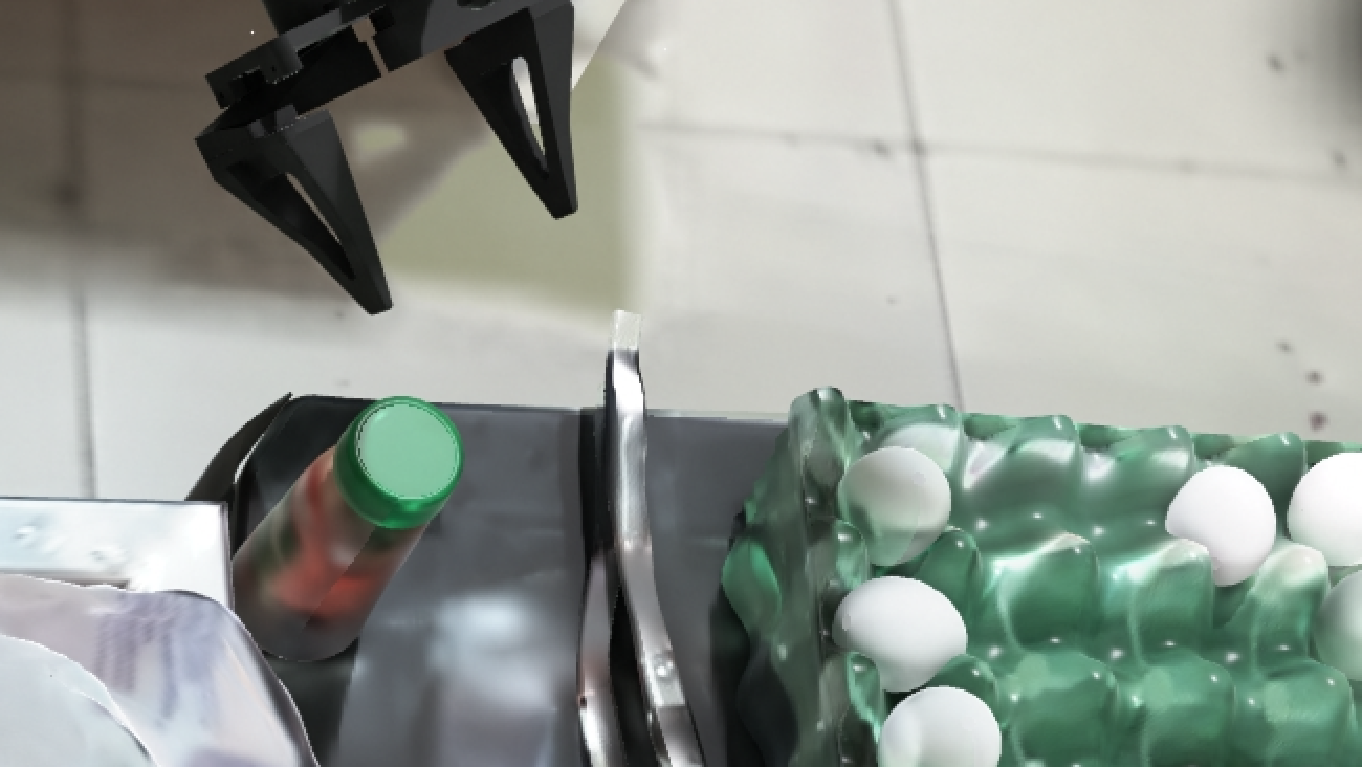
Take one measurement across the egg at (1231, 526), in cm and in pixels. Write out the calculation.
Physical size ≈ 4.3 cm
Edges: (1188, 480), (1263, 561)
Size in pixels = √((1263 - 1188)² + (561 - 480)²) = 110 px
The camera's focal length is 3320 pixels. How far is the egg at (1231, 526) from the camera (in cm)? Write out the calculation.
Distance from the camera = focal length × physical size / size in pixels = 3320 × 4.3 / 110 = 129.8 cm
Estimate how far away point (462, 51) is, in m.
1.22
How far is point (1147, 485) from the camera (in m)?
1.29
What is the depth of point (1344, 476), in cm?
128.7
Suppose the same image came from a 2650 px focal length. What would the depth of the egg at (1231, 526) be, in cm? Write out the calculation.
Distance from the camera = focal length × physical size / size in pixels = 2650 × 4.3 / 110 = 103.6 cm
